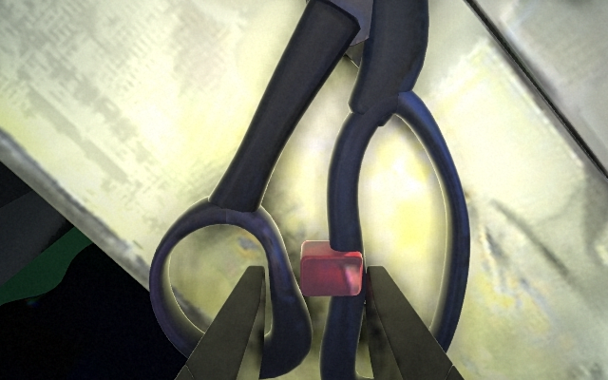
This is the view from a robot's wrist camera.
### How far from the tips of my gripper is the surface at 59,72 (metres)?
0.082

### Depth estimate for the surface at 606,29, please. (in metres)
0.125

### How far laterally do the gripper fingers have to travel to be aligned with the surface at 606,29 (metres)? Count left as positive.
-0.074

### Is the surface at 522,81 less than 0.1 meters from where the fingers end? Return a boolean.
true

